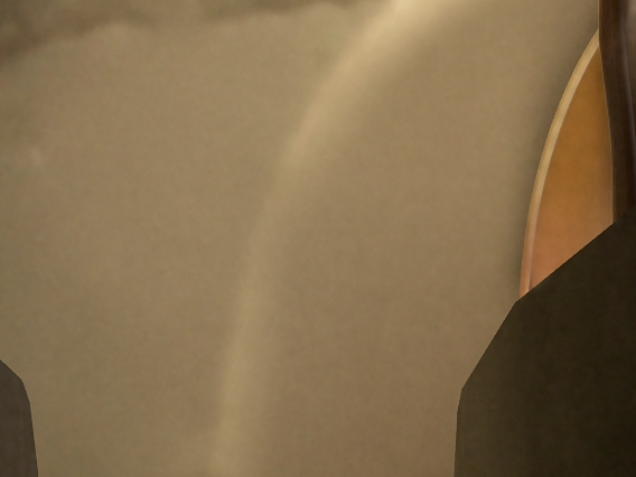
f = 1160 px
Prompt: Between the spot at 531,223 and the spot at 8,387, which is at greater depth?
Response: The spot at 531,223.

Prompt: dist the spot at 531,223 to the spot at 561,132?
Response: 26 mm.

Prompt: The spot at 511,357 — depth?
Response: 58 mm.

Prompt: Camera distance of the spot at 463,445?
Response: 77 mm.

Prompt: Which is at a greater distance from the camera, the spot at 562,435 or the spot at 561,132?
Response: The spot at 561,132.

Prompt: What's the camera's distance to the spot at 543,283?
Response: 51 mm.

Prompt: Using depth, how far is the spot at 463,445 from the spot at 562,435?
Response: 28 mm.

